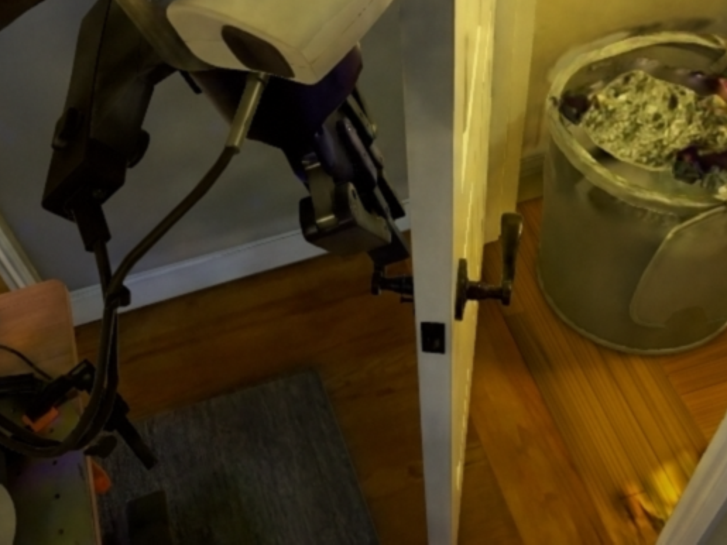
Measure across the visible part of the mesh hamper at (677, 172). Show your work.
Actual span: about 64.6 cm
Edges: (677, 31), (677, 352)
Span in pixels = 352 - 31 = 321 px
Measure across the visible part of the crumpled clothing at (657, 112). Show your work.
Actual span: about 16.8 cm
Edges: (640, 166), (667, 82)
Span in pixels = sqrt((667 - 640)^2 + (166 - 82)^2) = 88 px
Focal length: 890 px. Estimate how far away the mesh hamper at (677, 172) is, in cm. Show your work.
Distance = focal length * actual span / span in pixels = 890 * 64.6 / 321 = 179.1 cm
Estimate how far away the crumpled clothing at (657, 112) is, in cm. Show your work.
Distance = focal length * actual span / span in pixels = 890 * 16.8 / 88 = 169.9 cm
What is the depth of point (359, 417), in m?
1.835
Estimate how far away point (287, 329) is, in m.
1.985
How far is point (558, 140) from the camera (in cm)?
163.2
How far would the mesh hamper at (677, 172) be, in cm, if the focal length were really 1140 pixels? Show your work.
Distance = focal length * actual span / span in pixels = 1140 * 64.6 / 321 = 229.4 cm
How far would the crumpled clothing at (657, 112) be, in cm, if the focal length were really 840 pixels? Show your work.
Distance = focal length * actual span / span in pixels = 840 * 16.8 / 88 = 160.4 cm
